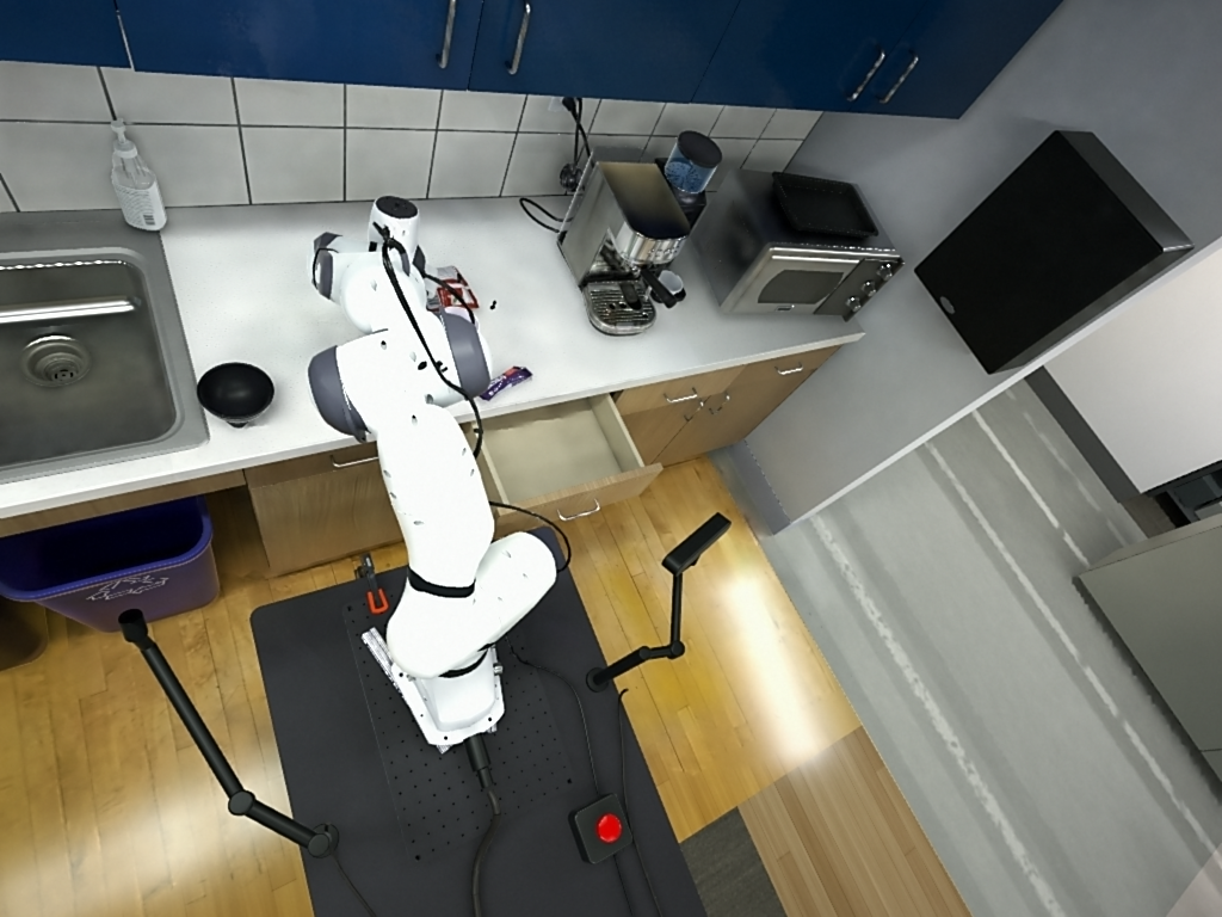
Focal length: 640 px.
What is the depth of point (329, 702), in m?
1.116
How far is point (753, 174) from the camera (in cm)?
173.9
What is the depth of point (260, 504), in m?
1.432
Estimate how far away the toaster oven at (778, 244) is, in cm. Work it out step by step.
True size ≈ 58.0 cm
Edge pixels: (689, 239), (897, 251)
Apparent size = √((897 − 689)² + (251 − 239)²) = 208 px
Depth = focal length × true size / apparent size = 640 × 58.0 / 208 = 178.5 cm
